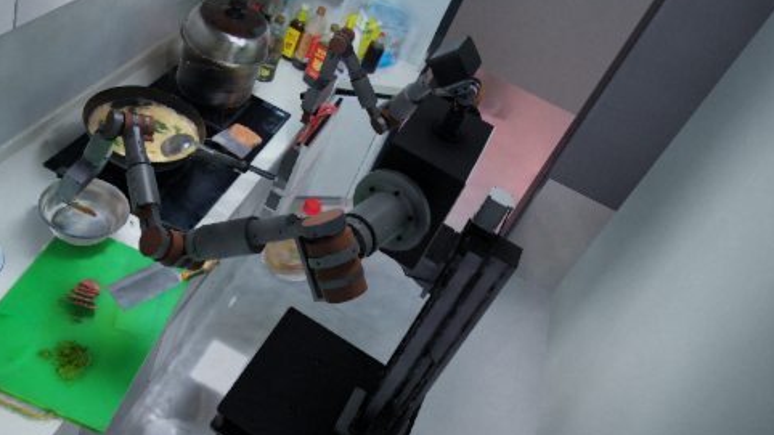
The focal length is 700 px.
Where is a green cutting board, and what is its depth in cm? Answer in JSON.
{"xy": [2, 334], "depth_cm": 149.9}
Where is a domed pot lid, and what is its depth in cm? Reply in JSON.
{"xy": [220, 16], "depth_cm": 218.2}
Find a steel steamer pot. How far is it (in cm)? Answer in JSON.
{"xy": [232, 87], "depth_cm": 225.4}
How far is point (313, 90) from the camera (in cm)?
219.1
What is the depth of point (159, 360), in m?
2.24
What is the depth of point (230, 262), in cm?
263.5
